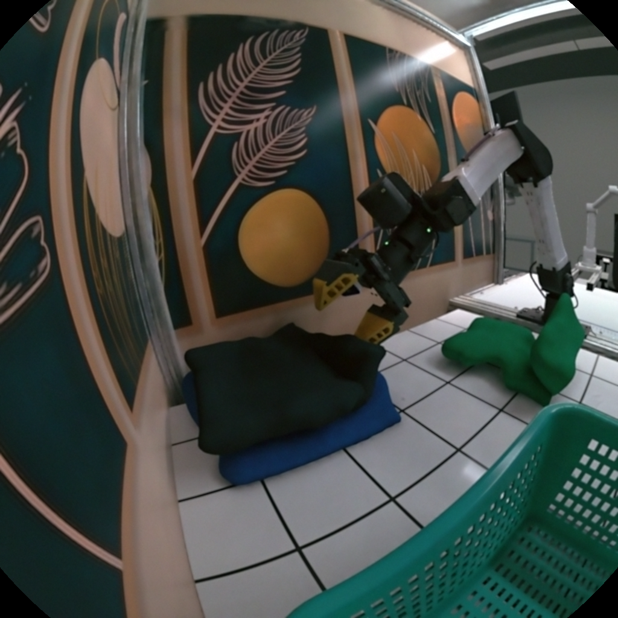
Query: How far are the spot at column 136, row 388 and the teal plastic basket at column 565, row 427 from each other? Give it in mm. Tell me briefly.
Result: Just about 397mm.
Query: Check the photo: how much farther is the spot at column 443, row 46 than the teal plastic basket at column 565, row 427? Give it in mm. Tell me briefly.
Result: About 403mm further away.
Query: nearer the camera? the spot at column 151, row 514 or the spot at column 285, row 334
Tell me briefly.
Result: Closer: the spot at column 151, row 514
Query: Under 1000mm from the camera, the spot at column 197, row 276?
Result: Yes
